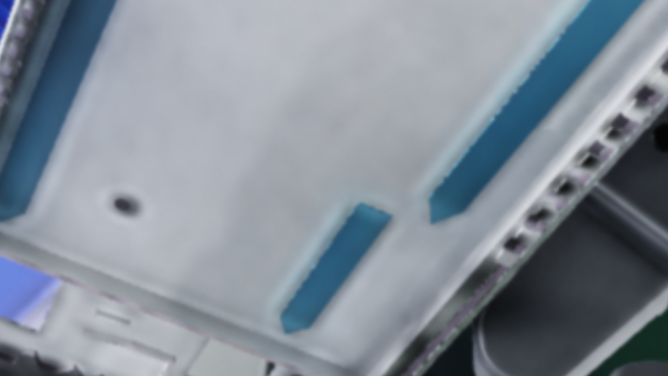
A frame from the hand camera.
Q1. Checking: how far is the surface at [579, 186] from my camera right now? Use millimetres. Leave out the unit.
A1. 195

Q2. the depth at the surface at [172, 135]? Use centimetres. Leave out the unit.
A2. 20.7

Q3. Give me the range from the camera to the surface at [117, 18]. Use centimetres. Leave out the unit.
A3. 19.2

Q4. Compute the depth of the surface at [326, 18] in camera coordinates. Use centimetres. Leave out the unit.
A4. 18.7

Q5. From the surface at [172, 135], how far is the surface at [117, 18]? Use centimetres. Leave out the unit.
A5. 2.1

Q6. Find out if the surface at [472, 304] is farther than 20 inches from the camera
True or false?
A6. False

